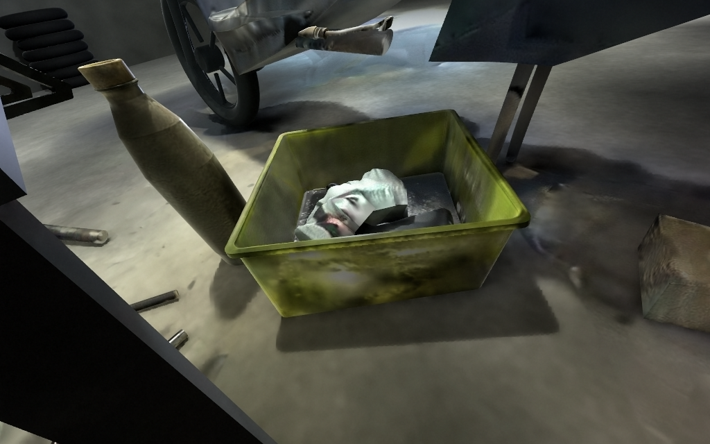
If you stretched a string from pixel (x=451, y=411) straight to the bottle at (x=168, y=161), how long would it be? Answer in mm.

474

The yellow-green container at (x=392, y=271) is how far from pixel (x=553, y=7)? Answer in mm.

374

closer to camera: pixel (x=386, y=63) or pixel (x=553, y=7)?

pixel (x=553, y=7)

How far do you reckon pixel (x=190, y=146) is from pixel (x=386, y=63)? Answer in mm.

1476

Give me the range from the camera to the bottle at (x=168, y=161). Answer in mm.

407

